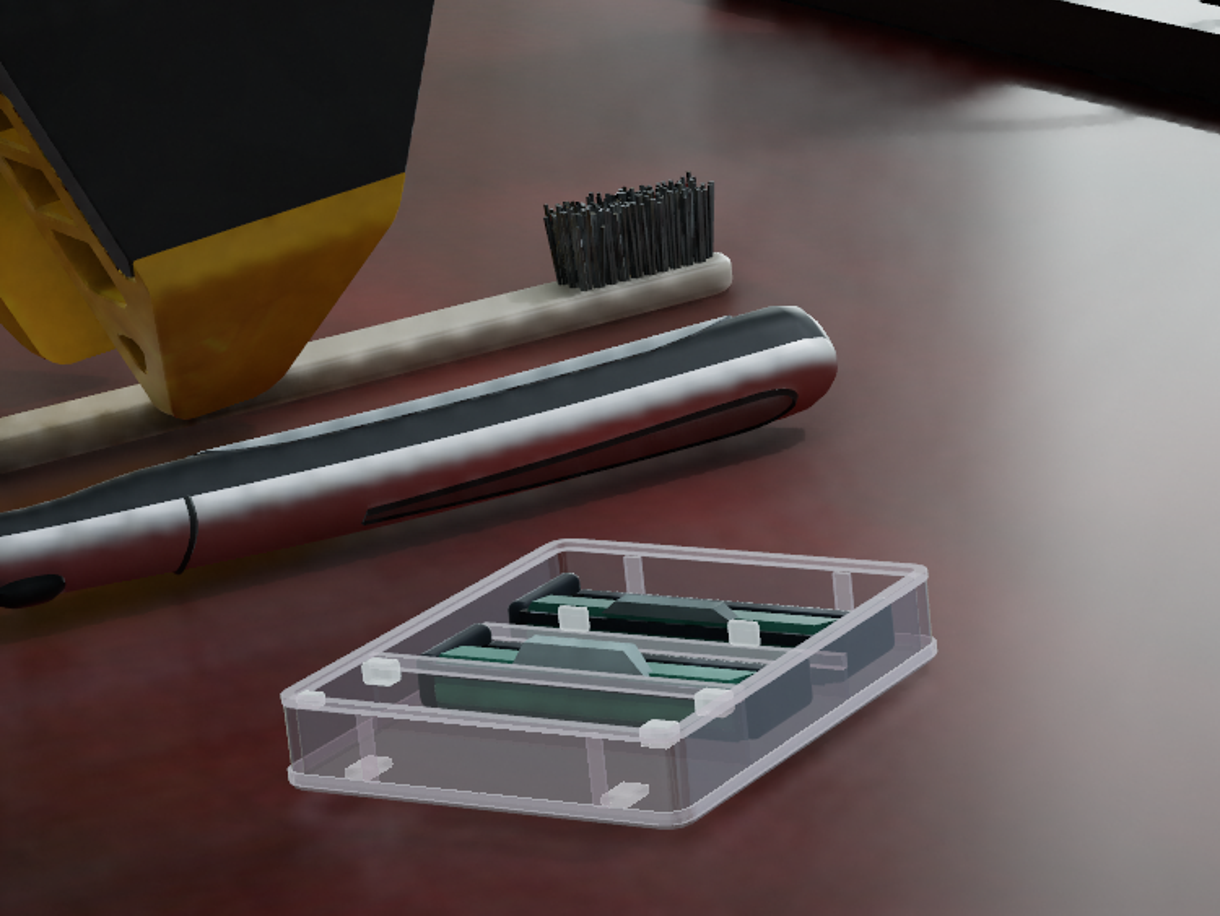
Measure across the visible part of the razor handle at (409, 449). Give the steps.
True size ≈ 1.3 cm
Edge pixels: (398, 403), (427, 515)
Size in the image = √((427 − 398)² + (515 − 403)²) = 116 px
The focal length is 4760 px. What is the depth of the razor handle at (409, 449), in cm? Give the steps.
Distance from the camera = focal length × true size ÷ size in the image = 4760 × 1.3 ÷ 116 = 53.3 cm
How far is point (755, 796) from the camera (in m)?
0.432
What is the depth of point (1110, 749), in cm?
43.6
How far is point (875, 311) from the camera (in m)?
0.602
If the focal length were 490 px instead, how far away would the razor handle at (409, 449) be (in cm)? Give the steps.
Distance from the camera = focal length × true size ÷ size in the image = 490 × 1.3 ÷ 116 = 5.5 cm
